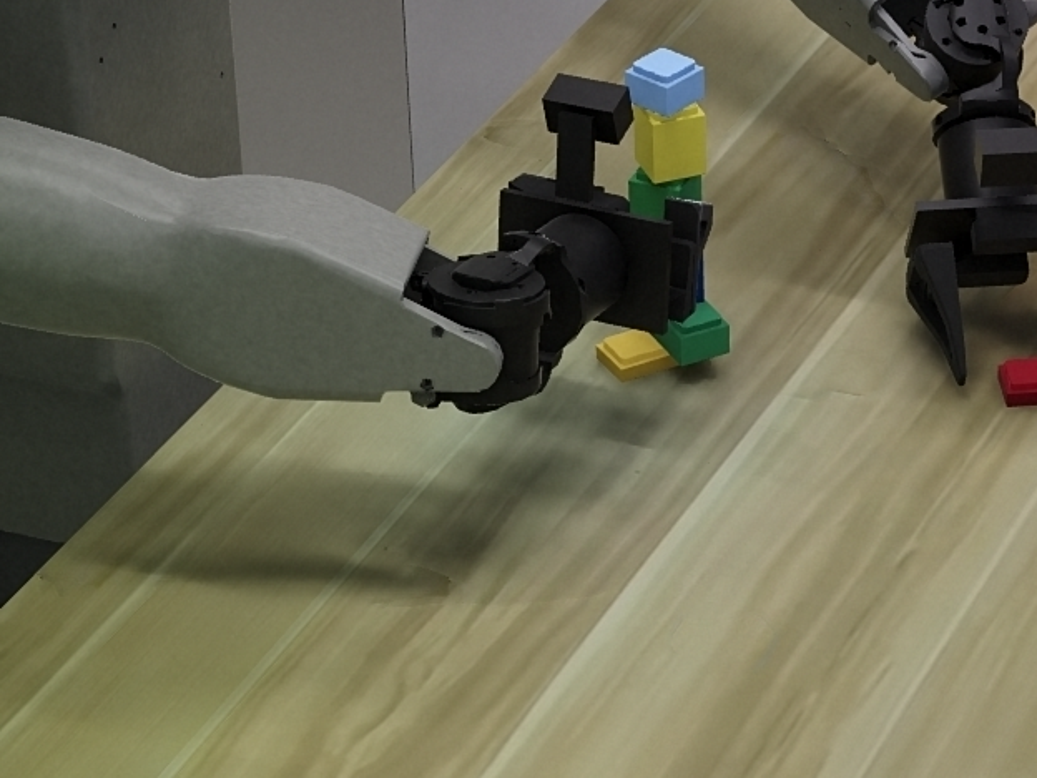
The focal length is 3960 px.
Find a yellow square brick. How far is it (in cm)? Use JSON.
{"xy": [687, 128], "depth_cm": 222.1}
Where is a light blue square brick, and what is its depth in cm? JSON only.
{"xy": [647, 78], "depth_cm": 220.8}
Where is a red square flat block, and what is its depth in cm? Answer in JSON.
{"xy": [1027, 378], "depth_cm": 226.1}
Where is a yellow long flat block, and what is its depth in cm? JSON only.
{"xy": [643, 356], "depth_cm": 228.3}
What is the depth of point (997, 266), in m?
2.314
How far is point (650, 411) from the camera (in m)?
2.255
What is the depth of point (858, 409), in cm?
225.8
